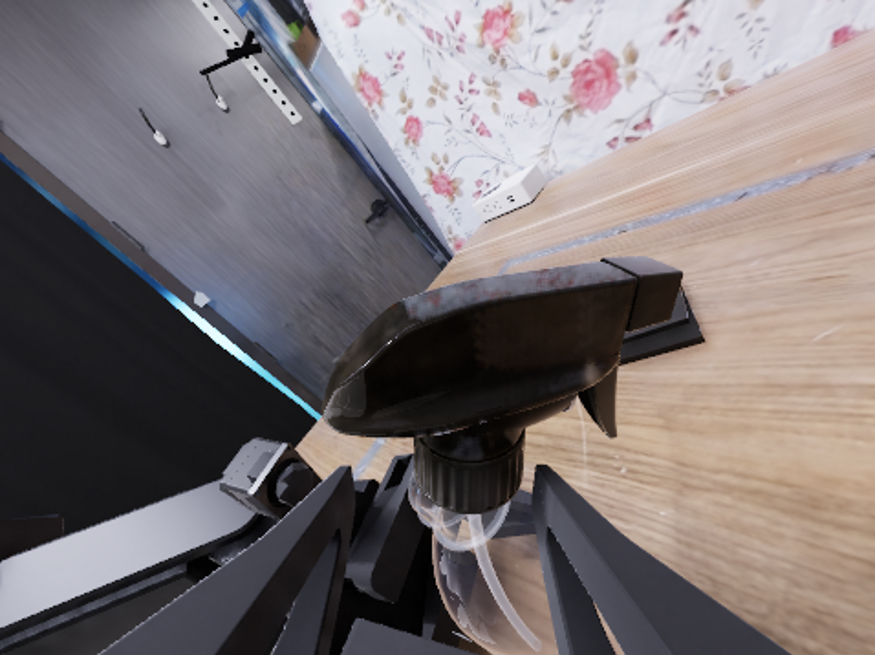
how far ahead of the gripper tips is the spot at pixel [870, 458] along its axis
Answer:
0.051 metres
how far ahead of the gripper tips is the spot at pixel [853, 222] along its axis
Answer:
0.186 metres
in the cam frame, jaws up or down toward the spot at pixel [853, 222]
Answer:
up
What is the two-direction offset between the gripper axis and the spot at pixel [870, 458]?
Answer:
0.187 metres to the right / 0.041 metres down
